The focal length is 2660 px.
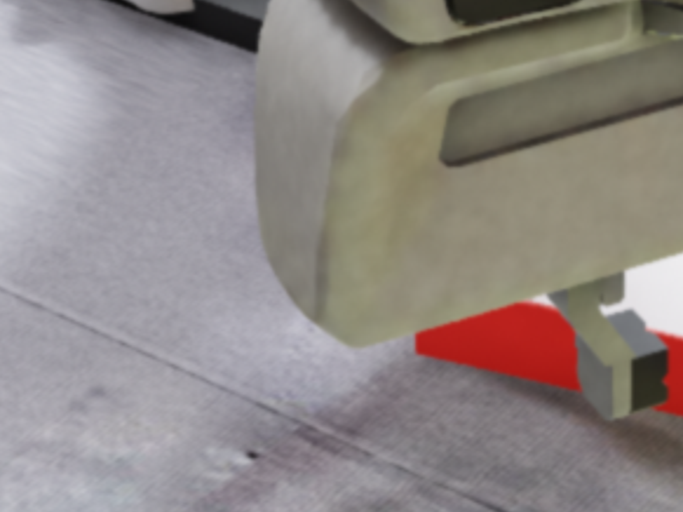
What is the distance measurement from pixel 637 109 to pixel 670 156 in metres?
0.014

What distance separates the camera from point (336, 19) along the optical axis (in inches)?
20.62

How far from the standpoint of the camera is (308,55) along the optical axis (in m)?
0.527

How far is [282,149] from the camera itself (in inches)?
21.26

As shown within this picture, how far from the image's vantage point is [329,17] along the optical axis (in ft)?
1.725

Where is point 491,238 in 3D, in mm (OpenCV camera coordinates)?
(31, -4, 545)

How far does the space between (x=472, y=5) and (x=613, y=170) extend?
6.8 centimetres

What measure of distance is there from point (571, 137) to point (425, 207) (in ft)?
0.110

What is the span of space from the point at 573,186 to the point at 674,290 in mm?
349

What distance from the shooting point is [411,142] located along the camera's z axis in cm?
52.3

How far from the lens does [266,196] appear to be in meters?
0.555

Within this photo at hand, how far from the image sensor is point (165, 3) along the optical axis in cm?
104.8

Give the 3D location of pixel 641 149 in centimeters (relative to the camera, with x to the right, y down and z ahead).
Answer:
(6.2, -2.2, 54.9)

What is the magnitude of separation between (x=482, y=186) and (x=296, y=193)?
0.123ft

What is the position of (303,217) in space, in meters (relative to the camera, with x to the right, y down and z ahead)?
(-0.008, -0.008, 0.534)

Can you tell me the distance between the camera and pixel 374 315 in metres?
0.543

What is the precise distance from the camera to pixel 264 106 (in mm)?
547
